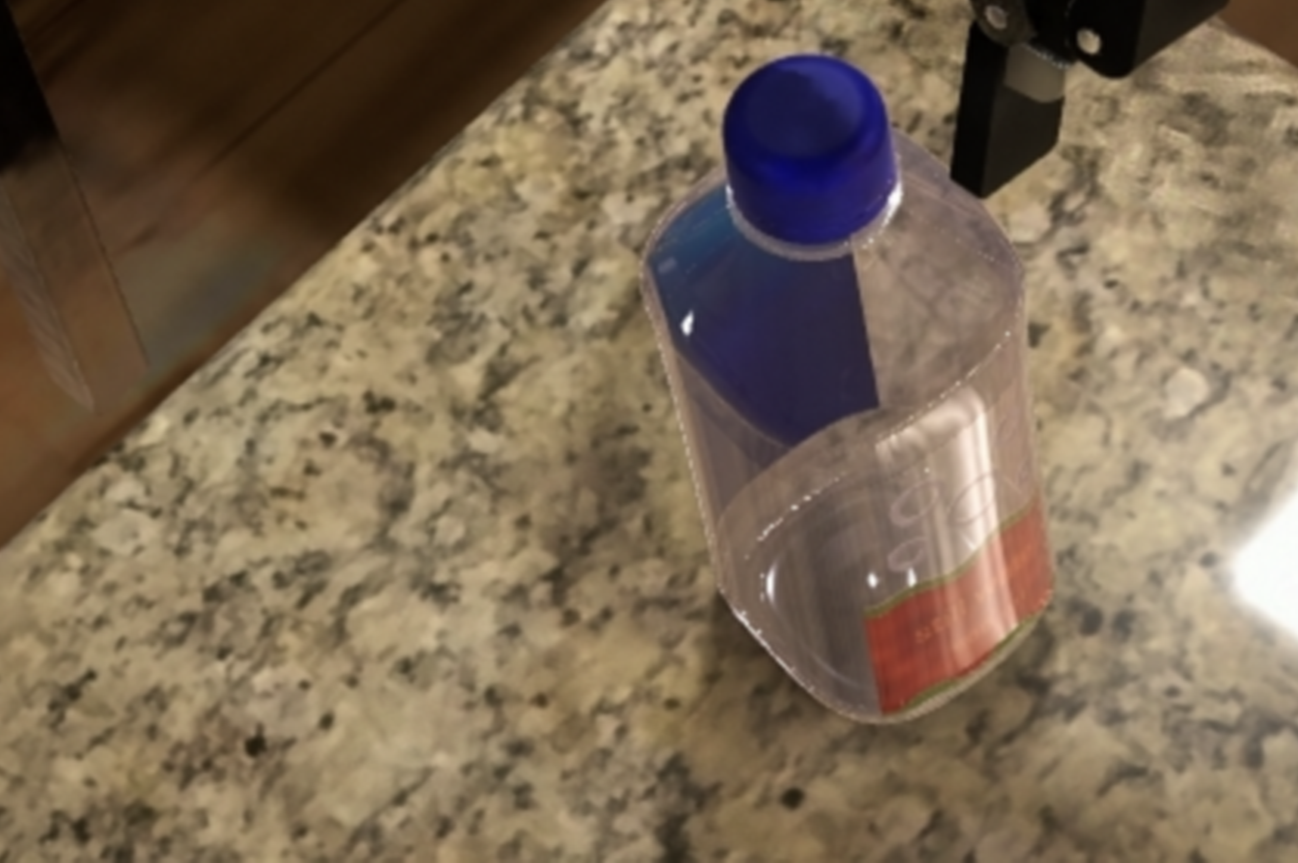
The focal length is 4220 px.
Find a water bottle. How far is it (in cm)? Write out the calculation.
Position in the image: (923, 544)
Opposite edges: (692, 472), (1033, 385)
Apparent span = √((1033 − 692)² + (472 − 385)²) = 352 px
True span ≈ 7.2 cm
Depth = focal length × true span / apparent span = 4220 × 7.2 / 352 = 86.3 cm
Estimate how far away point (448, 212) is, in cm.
97.4
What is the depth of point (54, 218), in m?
1.84
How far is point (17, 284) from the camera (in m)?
1.89
